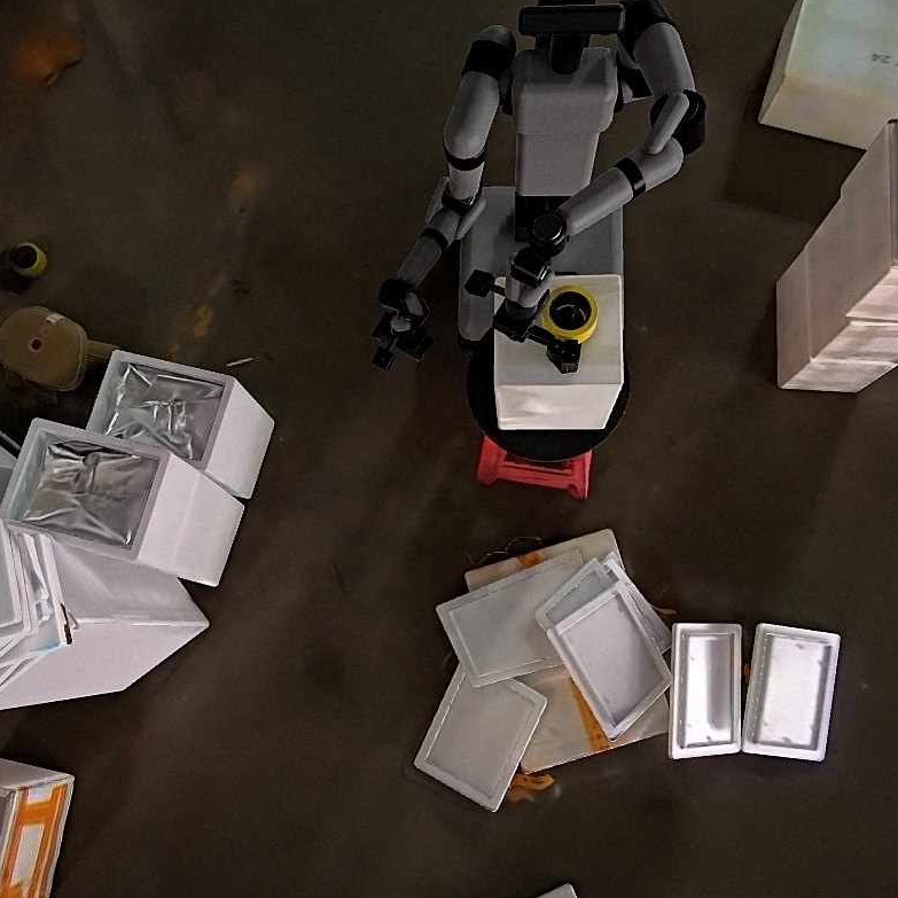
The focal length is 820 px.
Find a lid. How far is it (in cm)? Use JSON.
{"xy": [809, 669], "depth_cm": 225.7}
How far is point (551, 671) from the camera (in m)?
2.262
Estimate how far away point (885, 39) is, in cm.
238.8
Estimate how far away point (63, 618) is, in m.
1.506
